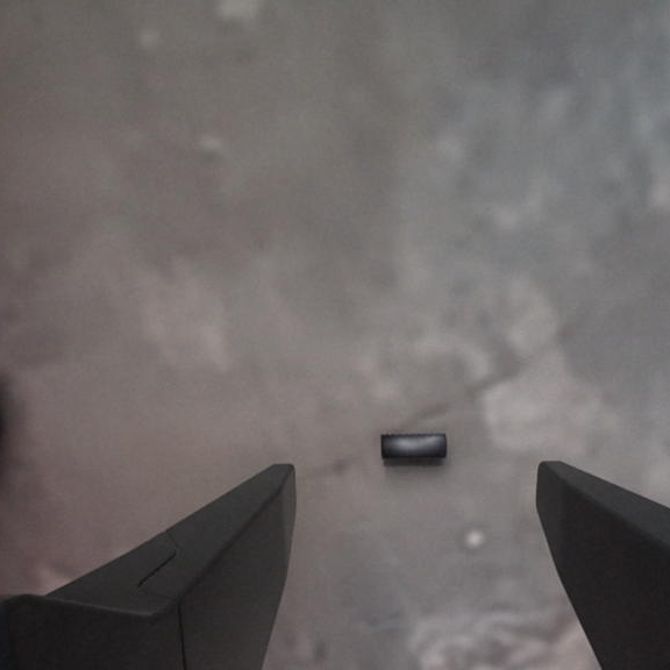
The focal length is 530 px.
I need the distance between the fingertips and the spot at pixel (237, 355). 0.052 metres.
